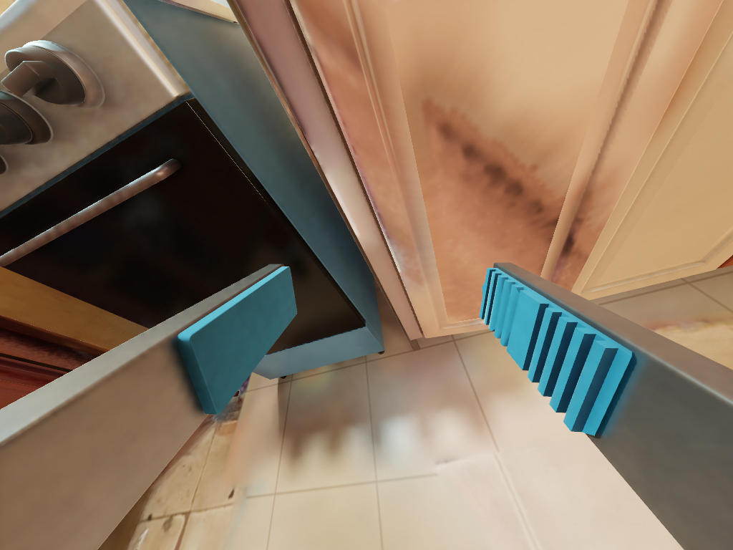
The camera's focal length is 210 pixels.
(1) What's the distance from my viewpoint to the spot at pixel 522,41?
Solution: 205mm
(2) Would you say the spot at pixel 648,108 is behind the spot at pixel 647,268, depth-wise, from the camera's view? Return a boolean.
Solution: false
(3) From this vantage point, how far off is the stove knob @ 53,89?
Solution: 208mm
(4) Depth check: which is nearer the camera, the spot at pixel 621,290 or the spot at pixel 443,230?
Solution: the spot at pixel 443,230
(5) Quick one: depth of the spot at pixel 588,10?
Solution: 191mm
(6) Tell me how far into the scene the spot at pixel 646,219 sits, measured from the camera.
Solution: 390mm
